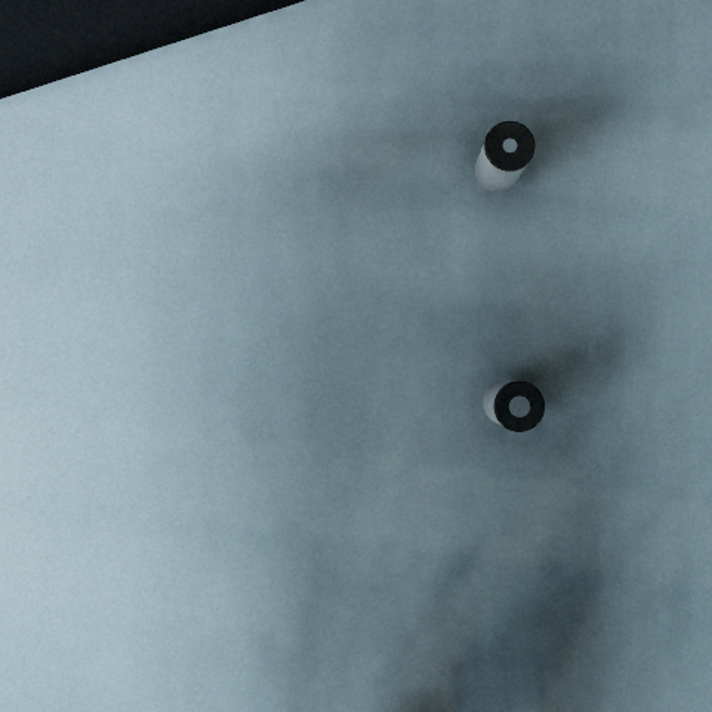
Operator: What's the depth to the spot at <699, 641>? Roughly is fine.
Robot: Somewhere near 17 centimetres.
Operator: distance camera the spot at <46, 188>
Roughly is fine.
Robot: 17 centimetres or so.
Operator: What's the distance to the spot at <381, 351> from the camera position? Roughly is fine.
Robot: Somewhere near 17 centimetres.
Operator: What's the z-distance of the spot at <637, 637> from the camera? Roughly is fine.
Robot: 17 centimetres, roughly.
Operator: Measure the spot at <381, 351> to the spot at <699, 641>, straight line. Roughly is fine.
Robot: ~7 centimetres
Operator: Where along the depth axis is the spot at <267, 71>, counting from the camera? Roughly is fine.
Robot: Somewhere near 17 centimetres.
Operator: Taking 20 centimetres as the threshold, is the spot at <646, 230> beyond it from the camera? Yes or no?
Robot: No
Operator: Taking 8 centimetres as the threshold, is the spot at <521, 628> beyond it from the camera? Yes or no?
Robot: Yes
